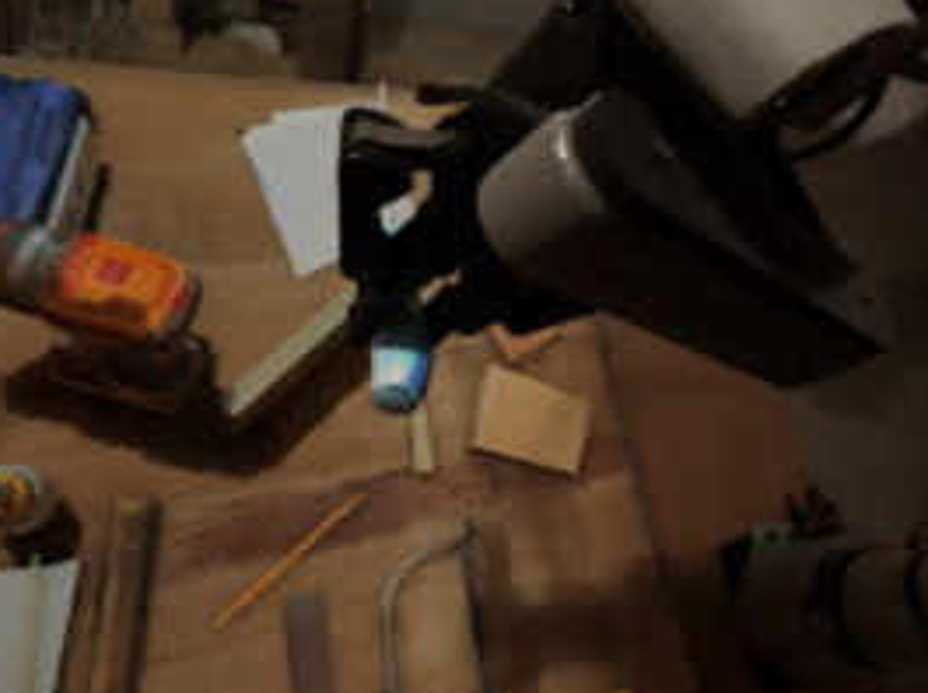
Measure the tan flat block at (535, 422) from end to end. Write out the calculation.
Physical span ~ 13.2 cm
Opposite edges: (476, 406), (586, 437)
Apparent span = sqrt((586 - 476)**2 + (437 - 406)**2) = 114 px
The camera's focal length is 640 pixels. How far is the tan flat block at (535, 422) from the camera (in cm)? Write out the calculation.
Distance from the camera = focal length * physical span / apparent span = 640 * 13.2 / 114 = 74.1 cm
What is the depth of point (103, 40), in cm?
126.8
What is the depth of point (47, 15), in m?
1.315
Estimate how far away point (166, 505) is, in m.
0.556
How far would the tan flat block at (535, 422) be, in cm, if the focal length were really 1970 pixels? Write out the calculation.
Distance from the camera = focal length * physical span / apparent span = 1970 * 13.2 / 114 = 228.1 cm
